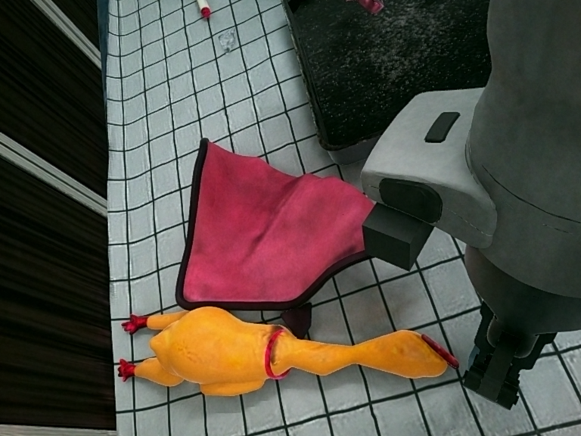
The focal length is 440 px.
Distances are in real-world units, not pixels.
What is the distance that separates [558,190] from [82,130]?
1.113 metres

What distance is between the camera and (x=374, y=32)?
0.535m

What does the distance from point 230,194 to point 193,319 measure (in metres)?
0.155

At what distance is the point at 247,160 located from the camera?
50.7cm

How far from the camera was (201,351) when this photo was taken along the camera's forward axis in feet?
1.235

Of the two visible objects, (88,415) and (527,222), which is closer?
(527,222)

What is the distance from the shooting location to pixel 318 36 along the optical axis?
562 millimetres

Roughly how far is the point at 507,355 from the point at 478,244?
0.083 meters

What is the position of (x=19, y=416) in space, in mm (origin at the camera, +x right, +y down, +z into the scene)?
(-368, 270, 604)

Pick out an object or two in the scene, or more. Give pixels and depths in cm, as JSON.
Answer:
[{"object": "pink cloth", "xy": [250, 221], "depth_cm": 46.2}, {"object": "orange rubber chicken", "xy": [209, 335], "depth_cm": 38.1}]

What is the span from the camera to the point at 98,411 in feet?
2.468

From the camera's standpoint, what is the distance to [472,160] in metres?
0.174

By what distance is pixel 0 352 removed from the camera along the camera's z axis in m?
0.620

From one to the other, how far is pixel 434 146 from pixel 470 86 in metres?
0.309

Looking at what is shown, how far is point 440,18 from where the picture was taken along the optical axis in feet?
1.670

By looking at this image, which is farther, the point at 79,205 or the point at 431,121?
the point at 79,205

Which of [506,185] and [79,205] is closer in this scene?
[506,185]

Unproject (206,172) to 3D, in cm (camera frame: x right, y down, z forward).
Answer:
(-8.6, -4.6, 45.5)
